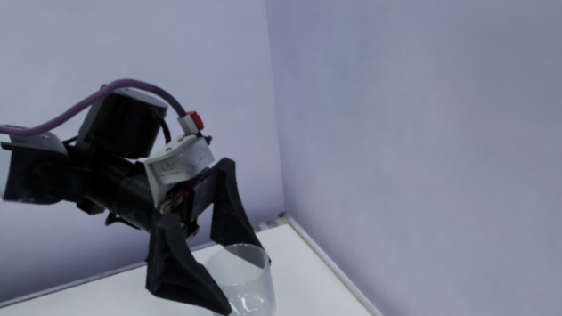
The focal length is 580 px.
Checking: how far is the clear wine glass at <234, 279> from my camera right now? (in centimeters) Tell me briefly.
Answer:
The clear wine glass at <234, 279> sits about 63.8 cm away.
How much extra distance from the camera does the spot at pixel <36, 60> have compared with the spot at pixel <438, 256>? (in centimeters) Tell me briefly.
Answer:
The spot at pixel <36, 60> is farther by 17.3 cm.
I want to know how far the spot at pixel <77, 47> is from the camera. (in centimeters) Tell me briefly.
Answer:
Estimated at 78.1 cm.
